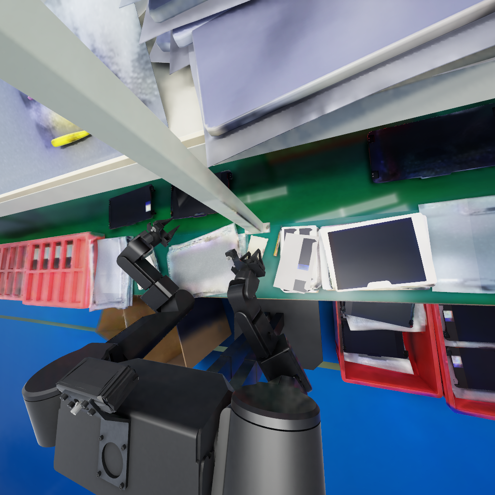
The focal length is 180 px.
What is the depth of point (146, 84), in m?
0.295
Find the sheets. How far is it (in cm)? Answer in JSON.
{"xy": [351, 257], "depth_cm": 57.1}
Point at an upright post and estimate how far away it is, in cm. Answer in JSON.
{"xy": [96, 90], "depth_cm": 15.7}
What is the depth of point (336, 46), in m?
0.168
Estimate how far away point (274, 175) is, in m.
0.752
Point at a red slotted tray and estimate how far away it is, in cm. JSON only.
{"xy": [73, 291], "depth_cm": 99.4}
